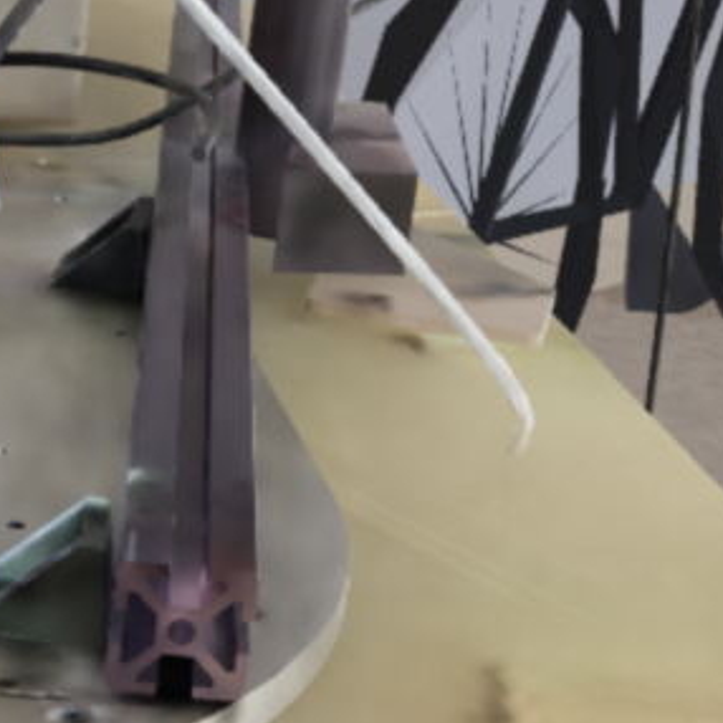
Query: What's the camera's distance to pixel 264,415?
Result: about 583 millimetres
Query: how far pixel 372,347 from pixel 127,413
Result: about 121 millimetres
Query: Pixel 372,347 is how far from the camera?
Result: about 678 millimetres
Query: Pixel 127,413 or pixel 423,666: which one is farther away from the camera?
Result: pixel 127,413
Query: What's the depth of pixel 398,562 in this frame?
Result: about 542 millimetres
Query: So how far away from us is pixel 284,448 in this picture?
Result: about 565 millimetres
